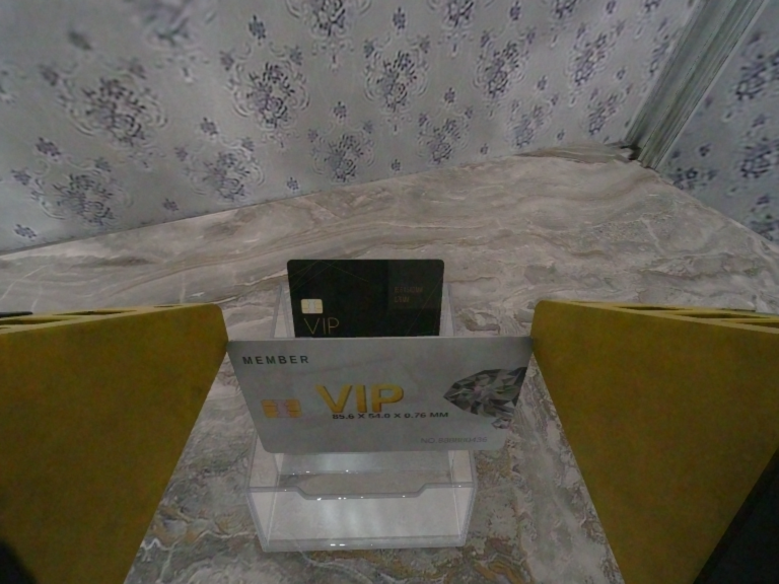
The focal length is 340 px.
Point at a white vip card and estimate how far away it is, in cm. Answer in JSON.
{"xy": [370, 406], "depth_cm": 10.8}
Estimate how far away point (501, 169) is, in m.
0.405
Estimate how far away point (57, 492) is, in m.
0.048
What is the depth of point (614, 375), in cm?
6.1
